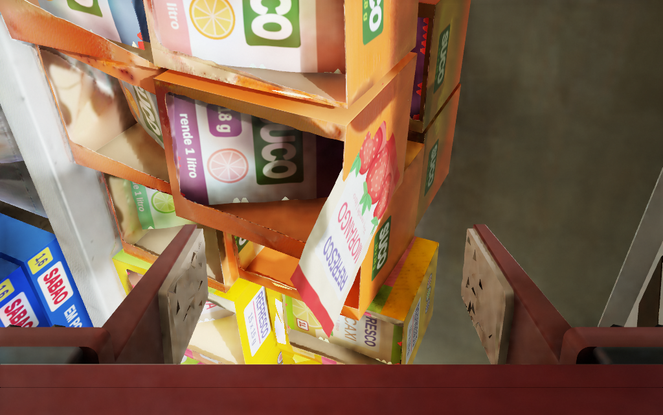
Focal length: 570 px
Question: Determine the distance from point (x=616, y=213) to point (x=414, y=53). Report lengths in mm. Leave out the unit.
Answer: 339

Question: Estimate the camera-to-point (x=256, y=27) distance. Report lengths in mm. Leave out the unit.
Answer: 263

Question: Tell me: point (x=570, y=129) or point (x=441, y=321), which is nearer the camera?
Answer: point (x=570, y=129)

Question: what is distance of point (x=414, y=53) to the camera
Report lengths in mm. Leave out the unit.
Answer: 311

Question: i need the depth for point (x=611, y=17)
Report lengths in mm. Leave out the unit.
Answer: 455

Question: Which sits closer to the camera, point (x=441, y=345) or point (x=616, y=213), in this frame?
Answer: point (x=616, y=213)

